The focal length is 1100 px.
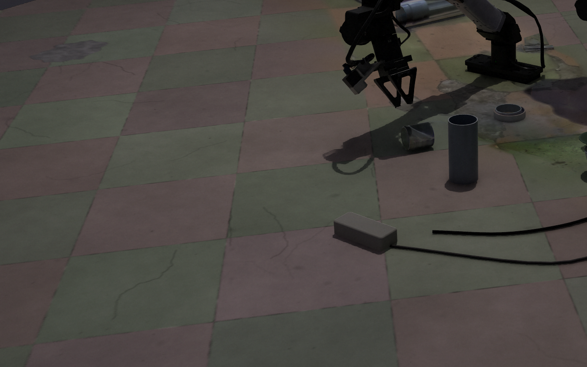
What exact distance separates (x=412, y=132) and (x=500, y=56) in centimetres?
49.6

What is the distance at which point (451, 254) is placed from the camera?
1984 mm

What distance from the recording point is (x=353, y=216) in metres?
2.093

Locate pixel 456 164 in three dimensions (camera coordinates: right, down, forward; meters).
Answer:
(0.332, -0.040, 2.231)

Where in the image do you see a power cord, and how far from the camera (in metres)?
[570, 223], 2.051 metres

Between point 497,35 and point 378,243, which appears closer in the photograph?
point 378,243

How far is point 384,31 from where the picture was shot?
2.365 meters

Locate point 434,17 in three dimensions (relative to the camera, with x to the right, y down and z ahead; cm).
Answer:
(41.5, -49.0, 323.5)

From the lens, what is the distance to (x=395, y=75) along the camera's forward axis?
7.677 ft

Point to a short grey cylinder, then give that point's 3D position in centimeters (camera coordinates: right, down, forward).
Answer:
[409,141], at (25.4, -9.3, 239.2)

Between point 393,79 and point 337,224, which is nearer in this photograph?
point 337,224

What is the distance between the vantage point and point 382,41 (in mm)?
2376

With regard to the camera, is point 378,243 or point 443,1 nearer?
point 378,243

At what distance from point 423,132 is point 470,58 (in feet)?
1.761

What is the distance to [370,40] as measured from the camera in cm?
234.7

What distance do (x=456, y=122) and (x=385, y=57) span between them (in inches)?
9.26

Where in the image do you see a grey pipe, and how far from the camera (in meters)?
(468, 152), 2.215 meters

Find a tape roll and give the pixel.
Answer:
(497,117)

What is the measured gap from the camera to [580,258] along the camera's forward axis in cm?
193.2

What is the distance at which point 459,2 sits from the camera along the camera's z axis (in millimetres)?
2567
